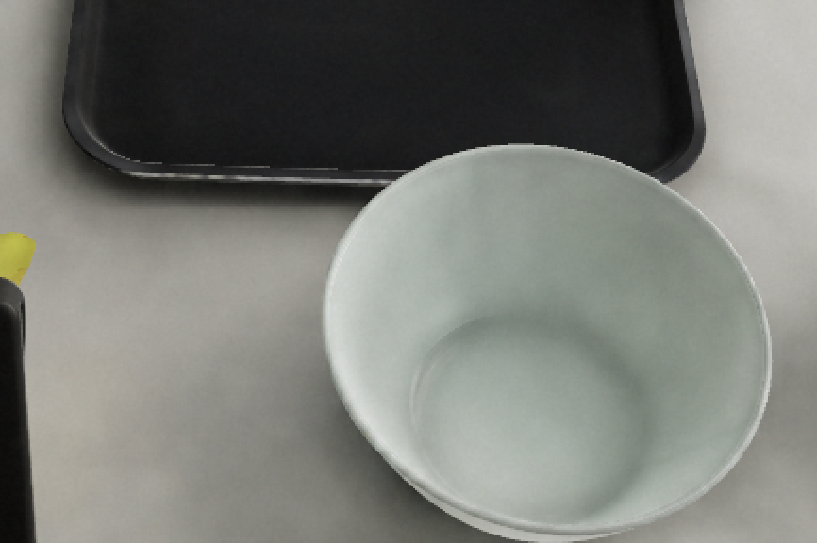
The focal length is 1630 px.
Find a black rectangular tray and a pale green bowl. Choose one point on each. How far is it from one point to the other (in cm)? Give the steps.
Black rectangular tray: at (304, 16), depth ≈ 55.8 cm
Pale green bowl: at (499, 404), depth ≈ 46.6 cm
Offset across the image ≈ 13.3 cm
Depth offset = 55.8 - 46.6 = 9.2 cm
Straight-line distance = √(offset across the image² + depth offset²) = √(13.3² + 9.2²) = 16.2 cm
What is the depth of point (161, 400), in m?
0.466
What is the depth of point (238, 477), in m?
0.453
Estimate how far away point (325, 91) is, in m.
0.538
